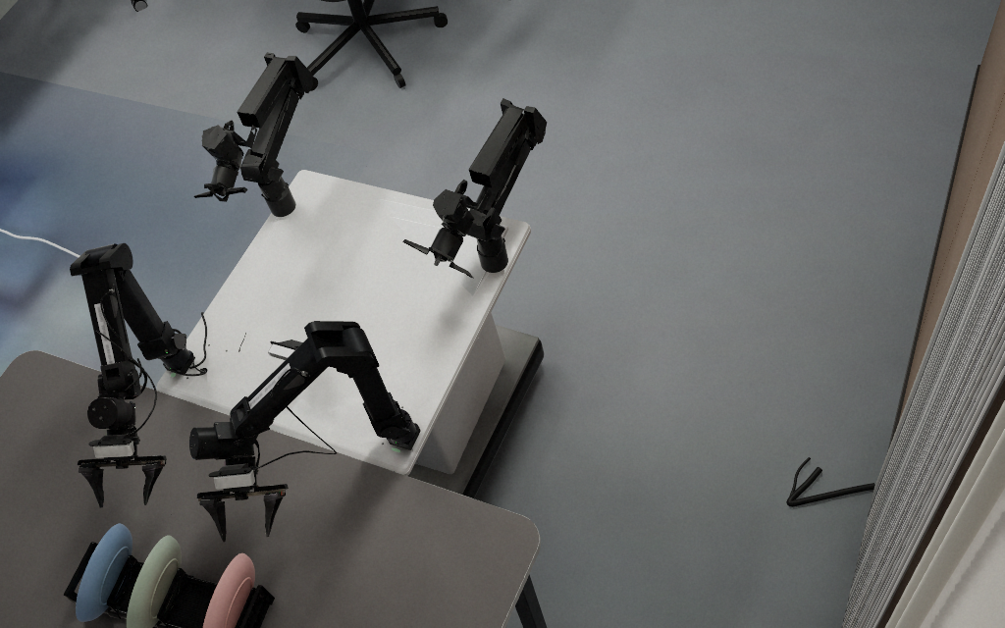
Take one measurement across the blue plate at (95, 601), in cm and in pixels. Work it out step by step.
Actual span ~ 19.4 cm
Edge pixels: (82, 621), (124, 525)
Span in the image = sqrt((124 - 82)**2 + (621 - 525)**2) = 105 px
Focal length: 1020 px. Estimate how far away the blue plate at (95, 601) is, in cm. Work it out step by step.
Distance = focal length * actual span / span in the image = 1020 * 19.4 / 105 = 188.5 cm
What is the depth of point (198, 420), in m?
2.322
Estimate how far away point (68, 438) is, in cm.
234.5
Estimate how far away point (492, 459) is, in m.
2.920
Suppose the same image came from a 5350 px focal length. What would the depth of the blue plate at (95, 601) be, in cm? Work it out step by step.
Distance = focal length * actual span / span in the image = 5350 * 19.4 / 105 = 988.5 cm
